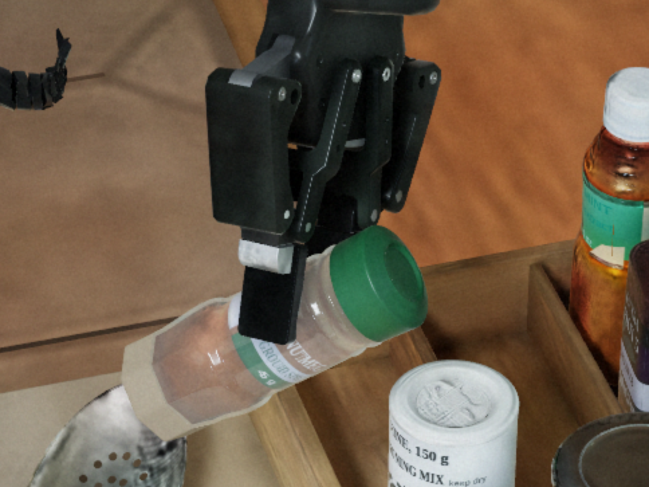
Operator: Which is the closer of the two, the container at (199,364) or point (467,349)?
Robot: The container at (199,364).
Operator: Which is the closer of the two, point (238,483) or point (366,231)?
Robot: Point (366,231).
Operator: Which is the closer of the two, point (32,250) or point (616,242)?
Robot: Point (616,242).
